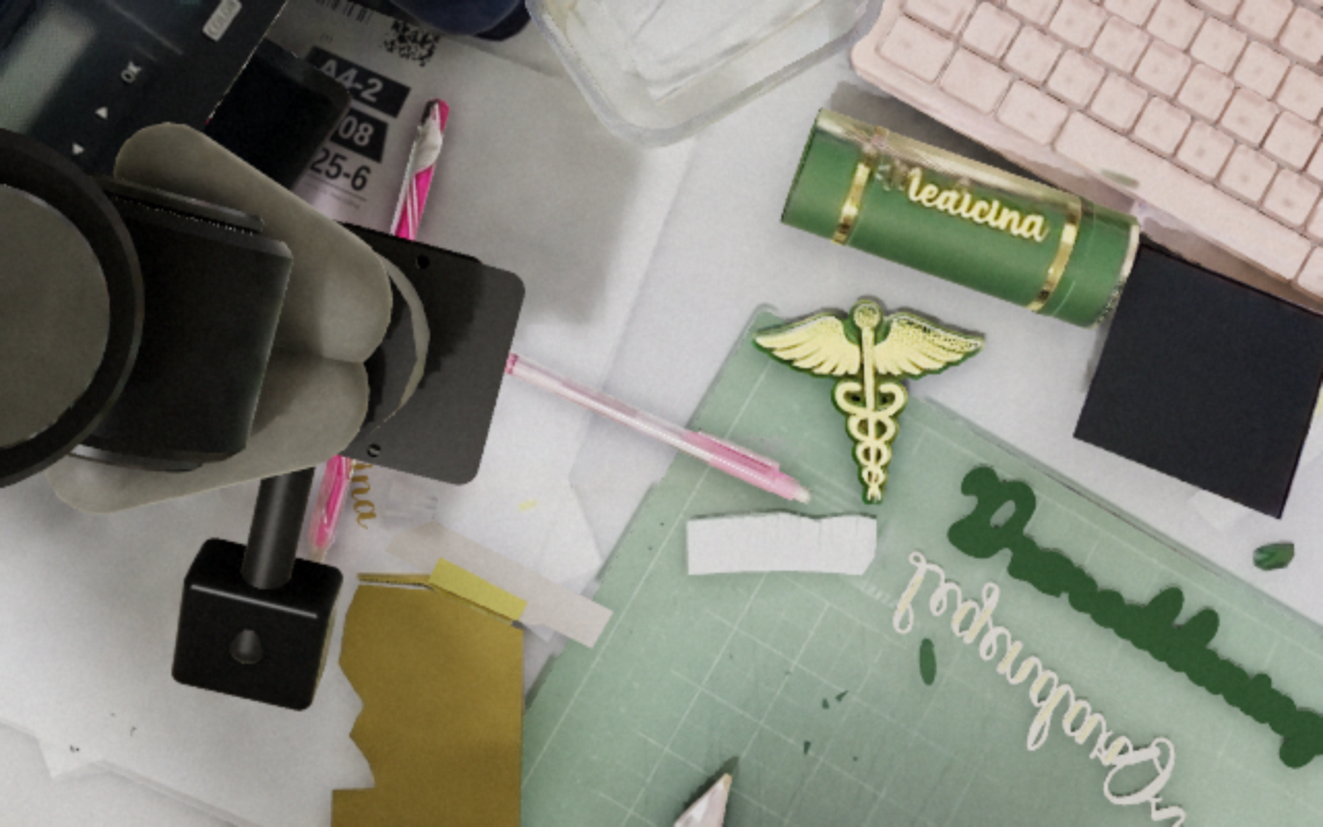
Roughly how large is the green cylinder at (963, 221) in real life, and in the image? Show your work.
True size ≈ 12.4 cm
Edges: (798, 164), (1126, 278)
Size in the image = √((1126 - 798)² + (278 - 164)²) = 347 px
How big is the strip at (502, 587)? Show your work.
True size ≈ 8.4 cm
Edges: (394, 533), (599, 635)
Size in the image = √((599 - 394)² + (635 - 533)²) = 229 px
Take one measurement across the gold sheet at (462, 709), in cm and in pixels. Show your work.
True size ≈ 5.9 cm
Edges: (361, 706), (524, 712)
Size in the image = √((524 - 361)² + (712 - 706)²) = 163 px
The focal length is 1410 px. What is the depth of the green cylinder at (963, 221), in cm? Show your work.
Distance from the camera = focal length · true size / size in the image = 1410 · 12.4 / 347 = 50.4 cm
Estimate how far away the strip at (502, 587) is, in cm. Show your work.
Distance from the camera = focal length · true size / size in the image = 1410 · 8.4 / 229 = 51.7 cm
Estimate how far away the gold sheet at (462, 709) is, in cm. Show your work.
Distance from the camera = focal length · true size / size in the image = 1410 · 5.9 / 163 = 51.0 cm
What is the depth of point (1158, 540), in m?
0.54
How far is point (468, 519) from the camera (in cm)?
52.4
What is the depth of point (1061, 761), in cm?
52.2
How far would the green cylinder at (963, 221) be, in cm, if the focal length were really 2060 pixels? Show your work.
Distance from the camera = focal length · true size / size in the image = 2060 · 12.4 / 347 = 73.6 cm
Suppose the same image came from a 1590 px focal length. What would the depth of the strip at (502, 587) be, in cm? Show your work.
Distance from the camera = focal length · true size / size in the image = 1590 · 8.4 / 229 = 58.3 cm
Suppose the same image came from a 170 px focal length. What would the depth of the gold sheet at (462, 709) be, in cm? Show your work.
Distance from the camera = focal length · true size / size in the image = 170 · 5.9 / 163 = 6.2 cm
